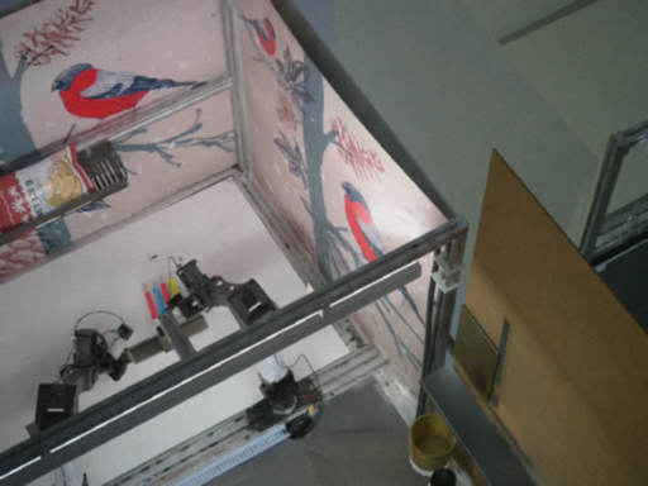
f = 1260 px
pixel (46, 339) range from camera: 3.5 m
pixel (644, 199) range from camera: 3.8 m
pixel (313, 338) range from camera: 3.5 m
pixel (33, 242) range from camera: 3.6 m
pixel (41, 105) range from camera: 3.2 m
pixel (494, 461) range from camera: 2.9 m
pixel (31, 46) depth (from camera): 3.1 m
